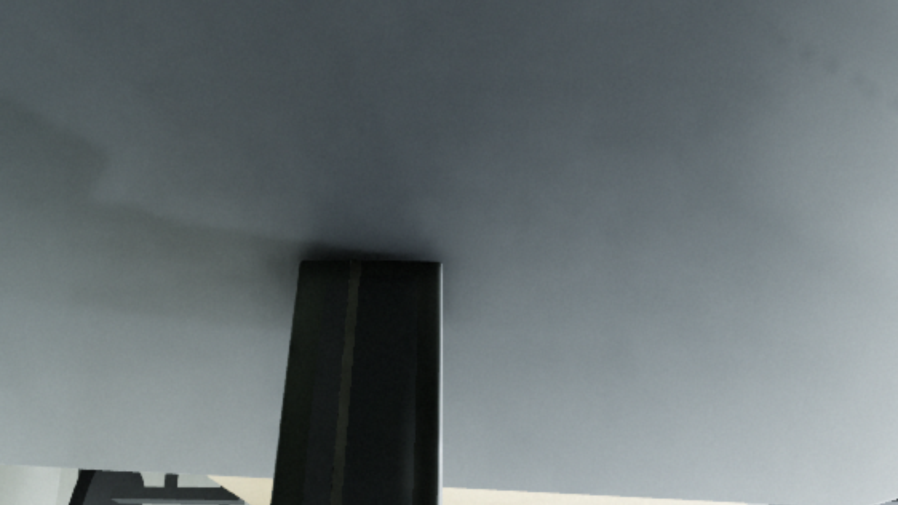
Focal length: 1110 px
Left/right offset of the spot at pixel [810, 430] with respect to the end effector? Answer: Right: 58 millimeters
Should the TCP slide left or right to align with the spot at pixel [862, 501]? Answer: Right
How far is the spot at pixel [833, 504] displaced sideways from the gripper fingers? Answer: Right: 82 millimeters
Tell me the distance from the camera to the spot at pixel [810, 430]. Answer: Approximately 155 millimeters
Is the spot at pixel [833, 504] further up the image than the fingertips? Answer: No
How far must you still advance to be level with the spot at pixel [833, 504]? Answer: Approximately 42 millimeters
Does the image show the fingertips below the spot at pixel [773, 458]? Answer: No
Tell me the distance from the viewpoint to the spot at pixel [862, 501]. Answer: Approximately 206 millimeters
